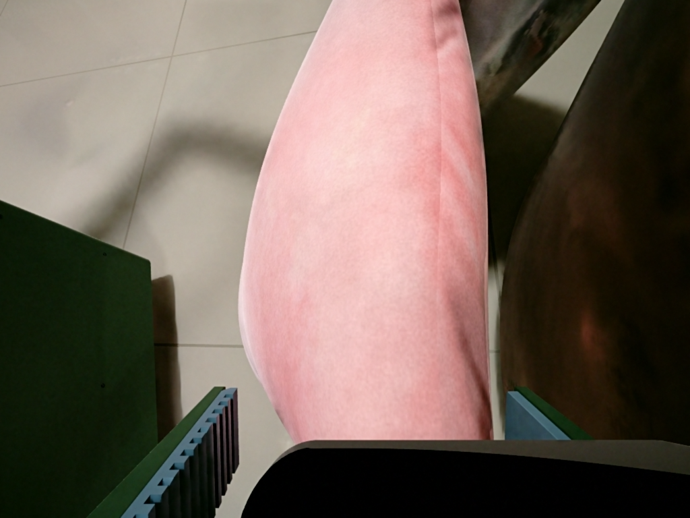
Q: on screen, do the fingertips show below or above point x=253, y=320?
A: Below
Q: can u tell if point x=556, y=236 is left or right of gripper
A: Right
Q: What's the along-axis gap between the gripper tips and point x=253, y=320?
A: 5.1cm
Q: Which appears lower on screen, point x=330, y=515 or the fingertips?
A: Point x=330, y=515
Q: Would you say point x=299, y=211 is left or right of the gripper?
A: Left
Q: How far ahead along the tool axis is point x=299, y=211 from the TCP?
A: 2.9cm
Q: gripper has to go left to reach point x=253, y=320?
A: Yes
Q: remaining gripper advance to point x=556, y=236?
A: 10.3cm
